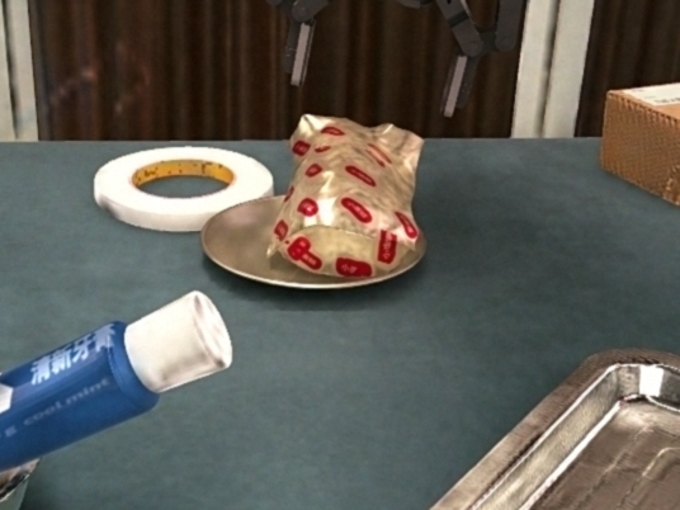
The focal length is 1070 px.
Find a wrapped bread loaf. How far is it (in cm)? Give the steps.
Location: (333, 166)
Edges: (288, 189), (410, 206)
Size in pixels = √((410 - 288)² + (206 - 189)²) = 123 px
Actual size ≈ 7.5 cm
Depth = focal length · actual size / size in pixels = 1070 · 7.5 / 123 = 65.2 cm
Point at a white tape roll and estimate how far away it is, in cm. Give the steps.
Location: (112, 197)
Edges: (93, 189), (272, 189)
Size in pixels = 272 - 93 = 179 px
Actual size ≈ 12.0 cm
Depth = focal length · actual size / size in pixels = 1070 · 12.0 / 179 = 71.7 cm
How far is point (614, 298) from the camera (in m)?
0.61
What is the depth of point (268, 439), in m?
0.48
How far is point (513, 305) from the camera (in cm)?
59.9
